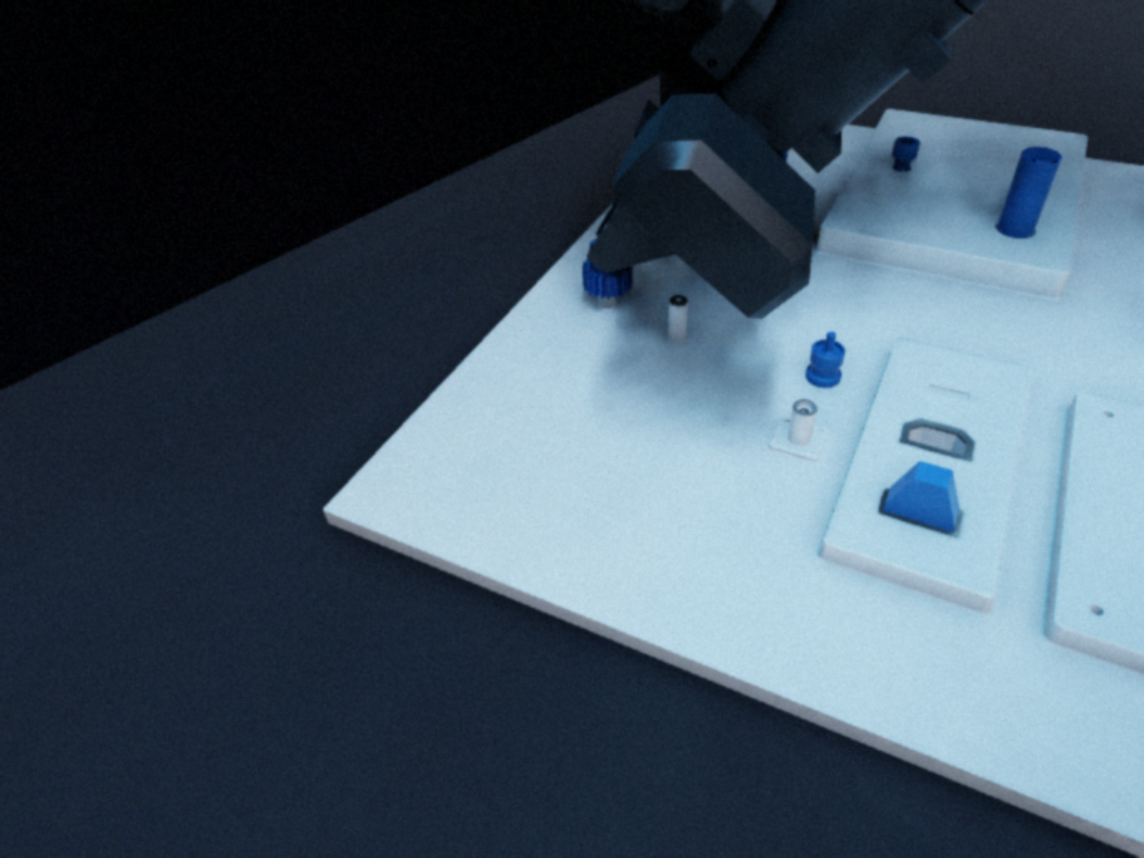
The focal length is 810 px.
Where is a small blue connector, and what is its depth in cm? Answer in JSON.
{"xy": [825, 374], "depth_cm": 31.4}
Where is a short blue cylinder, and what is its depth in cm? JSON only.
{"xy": [1030, 191], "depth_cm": 35.1}
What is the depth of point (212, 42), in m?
0.676
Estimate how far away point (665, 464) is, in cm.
29.2
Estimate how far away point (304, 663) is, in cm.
24.8
